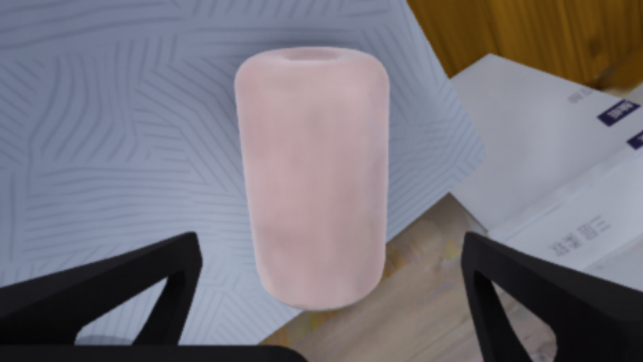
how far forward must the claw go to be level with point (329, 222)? 1.5 cm.
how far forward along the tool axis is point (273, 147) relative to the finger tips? 1.7 cm.
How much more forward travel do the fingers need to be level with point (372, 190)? 2.5 cm.
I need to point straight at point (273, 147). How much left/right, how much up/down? 2.1 cm to the left; 3.2 cm up.
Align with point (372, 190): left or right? Right.
